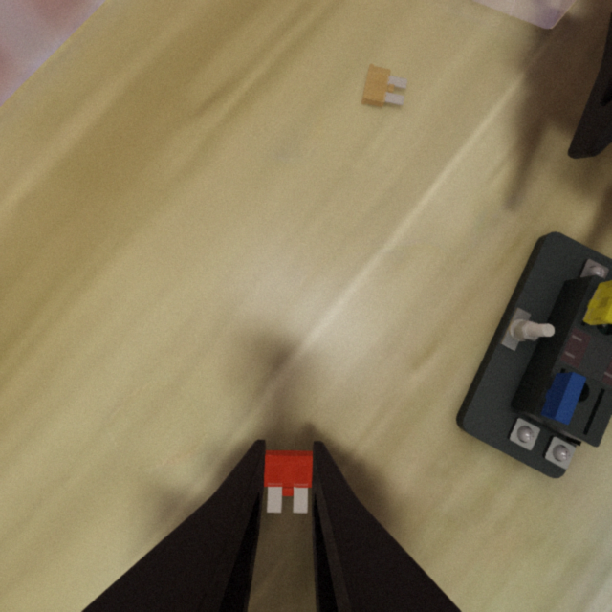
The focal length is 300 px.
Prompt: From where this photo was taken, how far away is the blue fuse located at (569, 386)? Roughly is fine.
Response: approximately 10 centimetres

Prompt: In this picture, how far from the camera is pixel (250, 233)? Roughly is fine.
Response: approximately 14 centimetres

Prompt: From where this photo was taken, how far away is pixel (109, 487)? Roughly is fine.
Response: approximately 13 centimetres

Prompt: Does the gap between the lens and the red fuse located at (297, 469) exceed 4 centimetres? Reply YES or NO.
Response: YES

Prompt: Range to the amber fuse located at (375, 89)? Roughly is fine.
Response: approximately 14 centimetres

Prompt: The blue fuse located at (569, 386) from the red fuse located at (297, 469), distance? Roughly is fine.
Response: approximately 10 centimetres

